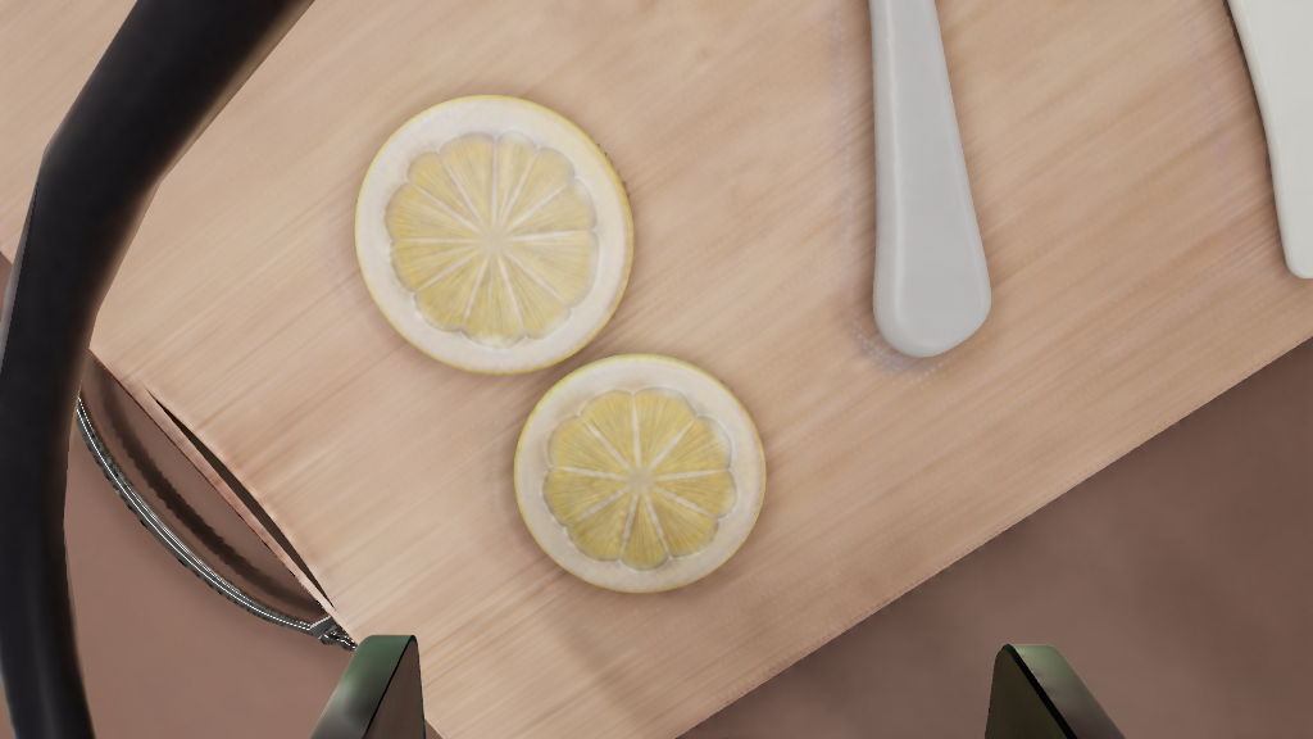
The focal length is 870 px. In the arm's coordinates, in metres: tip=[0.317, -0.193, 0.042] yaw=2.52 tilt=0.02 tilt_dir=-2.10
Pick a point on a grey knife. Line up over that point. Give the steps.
Grey knife: pixel (932, 266)
Going straight down, the gripper lands at: (679, 461)
Gap right in the picture ≈ 0.054 m
Gap up in the picture ≈ 0.045 m
Picture right, in the arm's axes = (cos(yaw), sin(yaw)) = (cos(2.52), sin(2.52)) = (-0.813, 0.582)
Picture up, in the arm's axes = (-sin(yaw), cos(yaw)) = (-0.582, -0.813)
Move = gap right × picture right + gap up × picture up = 0.054 × (-0.813, 0.582) + 0.045 × (-0.582, -0.813) = (-0.070, -0.005) m
Target = tip + move = (0.317, -0.193) + (-0.070, -0.005) = (0.247, -0.198) m
Distance to move = √((-0.070)² + (-0.005)²) = 0.070 m
Already lined up (within 0.02 m)? 0.070 ≥ 0.02, so no
